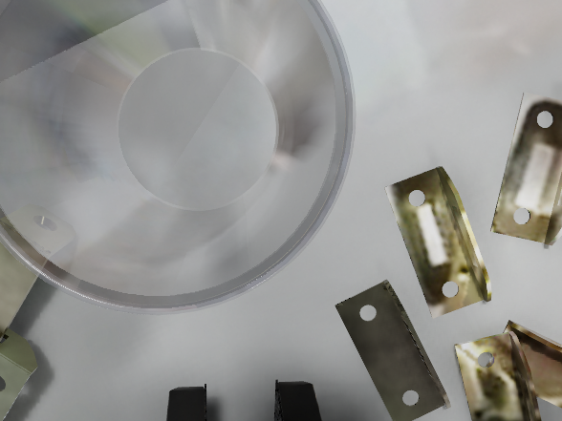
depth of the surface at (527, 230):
20.0 cm
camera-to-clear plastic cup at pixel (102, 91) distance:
17.9 cm
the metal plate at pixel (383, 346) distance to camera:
20.2 cm
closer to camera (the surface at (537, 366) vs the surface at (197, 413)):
The surface at (197, 413)
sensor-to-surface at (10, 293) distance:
18.2 cm
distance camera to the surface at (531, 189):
19.9 cm
